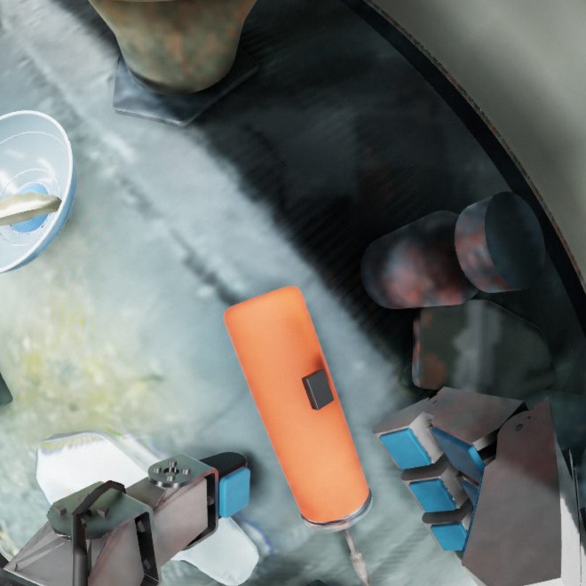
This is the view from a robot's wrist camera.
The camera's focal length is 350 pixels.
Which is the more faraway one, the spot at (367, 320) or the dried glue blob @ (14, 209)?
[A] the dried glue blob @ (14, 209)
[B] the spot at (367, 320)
B
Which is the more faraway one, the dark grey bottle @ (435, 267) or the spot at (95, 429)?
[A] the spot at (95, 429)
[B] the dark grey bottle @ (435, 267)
A
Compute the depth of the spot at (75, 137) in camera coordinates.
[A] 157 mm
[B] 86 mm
A
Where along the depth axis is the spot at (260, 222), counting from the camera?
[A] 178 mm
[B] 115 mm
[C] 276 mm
A
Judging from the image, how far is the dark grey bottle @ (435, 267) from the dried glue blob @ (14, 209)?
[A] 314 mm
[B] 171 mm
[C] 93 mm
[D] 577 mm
B
